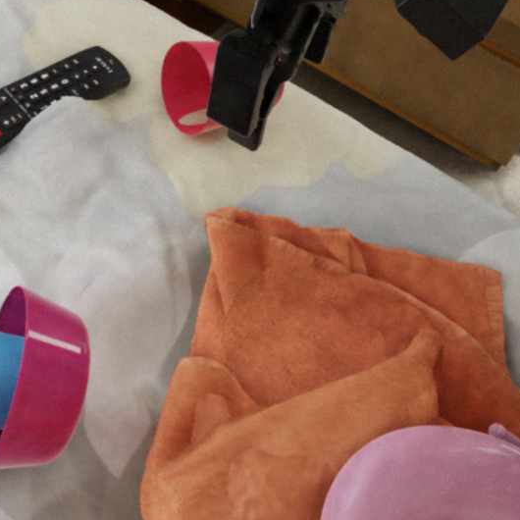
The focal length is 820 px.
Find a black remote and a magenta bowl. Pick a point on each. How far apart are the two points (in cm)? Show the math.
Black remote: at (100, 74), depth ≈ 71.1 cm
Magenta bowl: at (61, 379), depth ≈ 48.6 cm
Difference in the image plane ≈ 22.9 cm
Depth difference = 71.1 − 48.6 = 22.5 cm
Distance = √(difference in the image plane² + depth difference²) = √(22.9² + 22.5²) = 32.1 cm
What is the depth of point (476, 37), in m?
0.341
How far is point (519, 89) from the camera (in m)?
1.501
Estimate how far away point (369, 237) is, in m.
0.698
